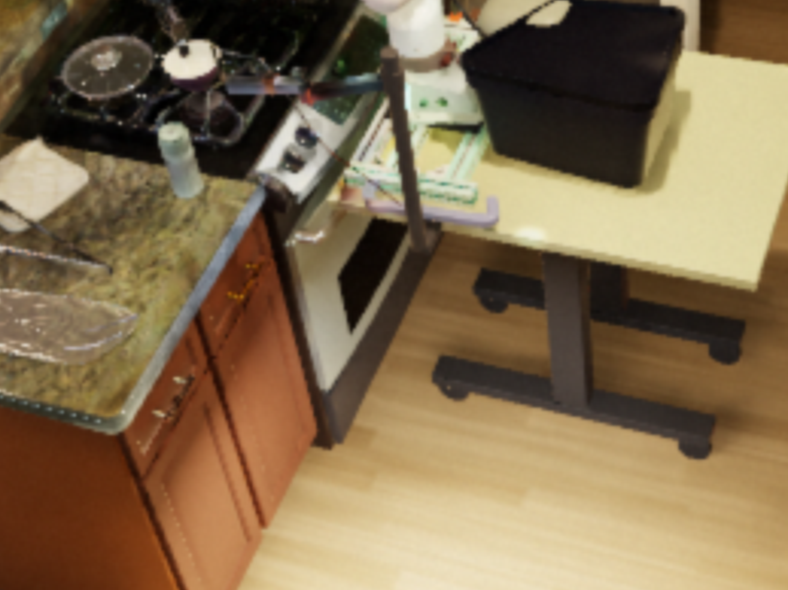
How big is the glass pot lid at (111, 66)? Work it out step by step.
Real size: about 18.4 cm
Edge pixels: (64, 66), (151, 66)
Size in the image = 151 - 64 = 87 px
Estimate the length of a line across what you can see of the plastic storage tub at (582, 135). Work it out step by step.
Real size: about 35.9 cm
Edge pixels: (490, 144), (668, 108)
Size in the image = sqrt((668 - 490)^2 + (144 - 108)^2) = 182 px
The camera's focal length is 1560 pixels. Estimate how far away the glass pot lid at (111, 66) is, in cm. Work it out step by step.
Distance from the camera = focal length * real size / size in the image = 1560 * 18.4 / 87 = 329.9 cm
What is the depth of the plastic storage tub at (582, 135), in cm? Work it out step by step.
Distance from the camera = focal length * real size / size in the image = 1560 * 35.9 / 182 = 307.7 cm
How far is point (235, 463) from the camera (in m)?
3.186
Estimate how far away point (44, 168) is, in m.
3.111
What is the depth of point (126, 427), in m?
2.677
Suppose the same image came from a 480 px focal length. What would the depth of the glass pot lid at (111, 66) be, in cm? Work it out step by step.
Distance from the camera = focal length * real size / size in the image = 480 * 18.4 / 87 = 101.5 cm
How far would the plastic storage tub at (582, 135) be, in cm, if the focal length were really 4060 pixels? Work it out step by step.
Distance from the camera = focal length * real size / size in the image = 4060 * 35.9 / 182 = 800.8 cm
